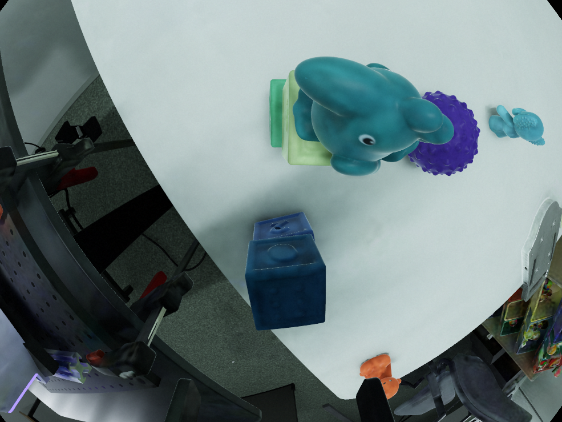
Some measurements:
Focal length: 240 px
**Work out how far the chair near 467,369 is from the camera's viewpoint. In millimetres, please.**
about 784 mm

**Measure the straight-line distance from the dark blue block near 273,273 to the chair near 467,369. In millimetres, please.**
about 1441 mm

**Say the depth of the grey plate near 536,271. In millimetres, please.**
about 319 mm

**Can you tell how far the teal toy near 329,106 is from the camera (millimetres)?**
about 68 mm

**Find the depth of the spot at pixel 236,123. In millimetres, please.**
about 219 mm

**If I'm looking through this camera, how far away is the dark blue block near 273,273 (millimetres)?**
about 150 mm

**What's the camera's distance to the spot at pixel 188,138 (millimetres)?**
about 220 mm

